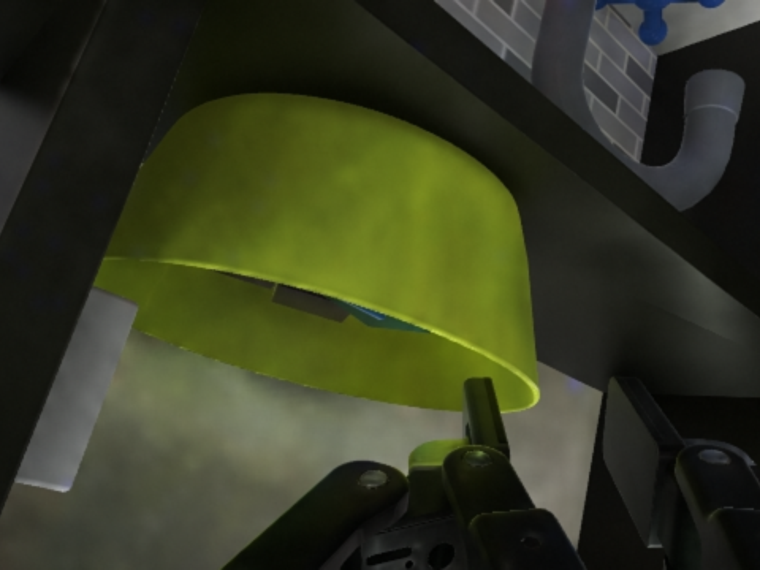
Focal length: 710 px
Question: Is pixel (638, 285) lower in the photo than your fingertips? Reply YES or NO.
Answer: NO.

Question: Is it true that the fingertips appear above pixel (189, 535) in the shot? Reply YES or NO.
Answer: YES.

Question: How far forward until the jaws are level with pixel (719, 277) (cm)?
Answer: It's 4.4 cm.

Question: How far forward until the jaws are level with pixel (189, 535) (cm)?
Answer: It's 3.7 cm.

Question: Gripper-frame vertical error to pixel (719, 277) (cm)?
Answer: Go 2.1 cm up.

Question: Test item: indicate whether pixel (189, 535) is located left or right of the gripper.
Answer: Left.

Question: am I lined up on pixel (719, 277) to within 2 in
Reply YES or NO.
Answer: NO

